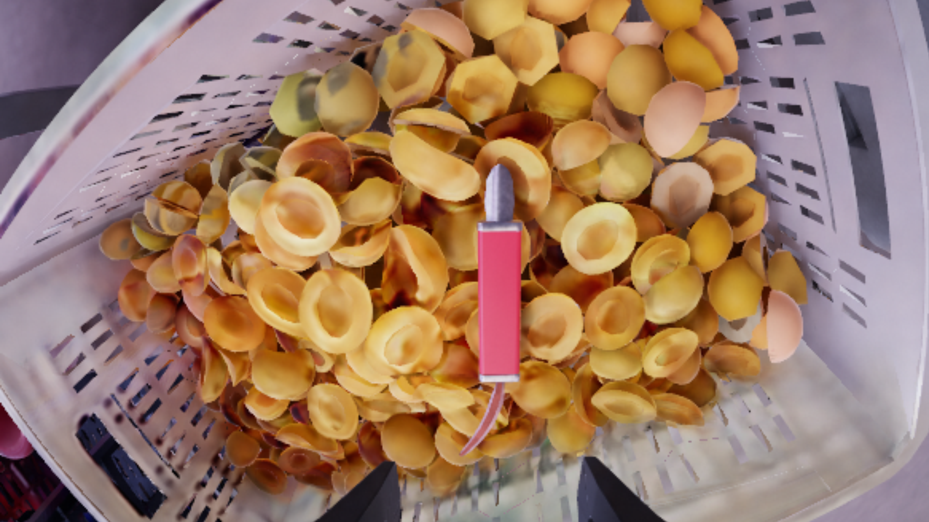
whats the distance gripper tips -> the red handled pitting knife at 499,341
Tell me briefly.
169 mm from the fingertips.
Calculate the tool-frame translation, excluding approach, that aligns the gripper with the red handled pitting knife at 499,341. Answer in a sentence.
The gripper should go 2 mm right and 50 mm down.
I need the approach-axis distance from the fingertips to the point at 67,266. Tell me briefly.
Around 181 mm to go.
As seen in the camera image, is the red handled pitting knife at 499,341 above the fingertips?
Yes.
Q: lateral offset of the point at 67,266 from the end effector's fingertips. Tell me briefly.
Roughly 342 mm left.
